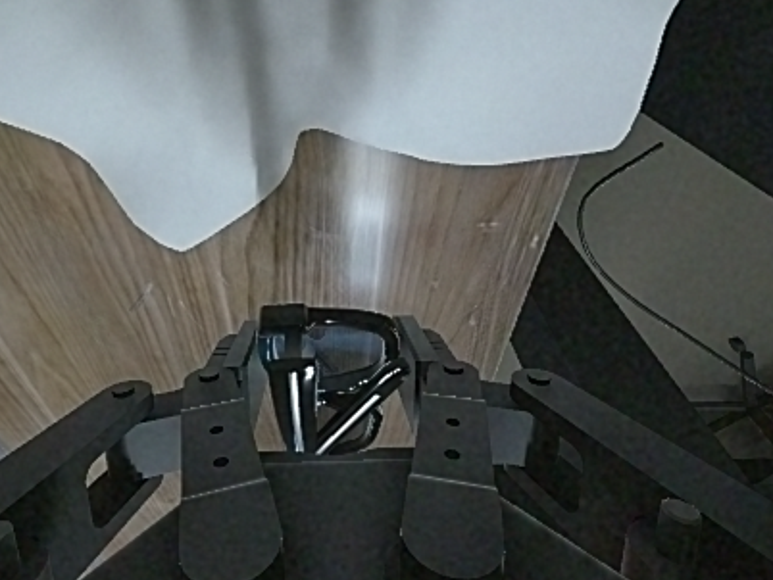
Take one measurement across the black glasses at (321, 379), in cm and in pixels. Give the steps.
True size ≈ 3.5 cm
Endpoints: (267, 379), (405, 379)
Size in pixels = 405 - 267 = 138 px
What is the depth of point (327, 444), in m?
0.127
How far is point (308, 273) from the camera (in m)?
0.305
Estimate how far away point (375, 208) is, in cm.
27.4
